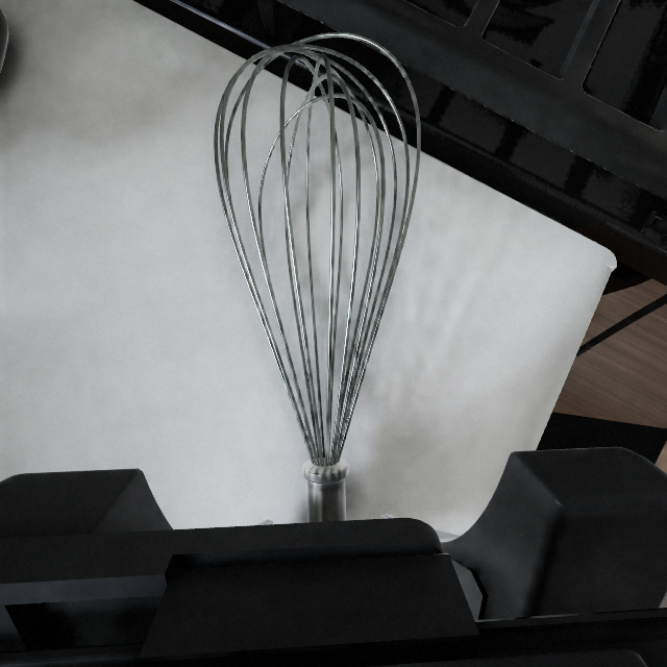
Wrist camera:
I'm wondering how far the spot at (191, 229) is from the metal whisk near (334, 472). (Unit: cm)
13.4
What's the distance from my viewpoint to the spot at (600, 192), in cm?
18.7
Work out how far the metal whisk near (334, 472) is from the camera's viewpoint. (Unit: cm)
12.9
